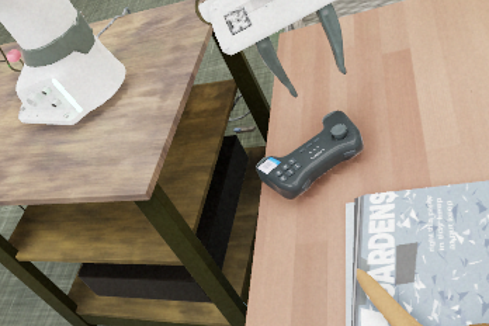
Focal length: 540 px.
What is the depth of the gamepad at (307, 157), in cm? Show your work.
True size ≈ 14.9 cm
Endpoints: (268, 185), (355, 125)
Apparent size = sqrt((355 - 268)^2 + (185 - 125)^2) = 106 px
Depth = focal length * true size / apparent size = 540 * 14.9 / 106 = 75.9 cm
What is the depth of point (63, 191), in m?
0.83
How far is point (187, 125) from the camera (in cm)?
117.0
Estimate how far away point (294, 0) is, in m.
0.71
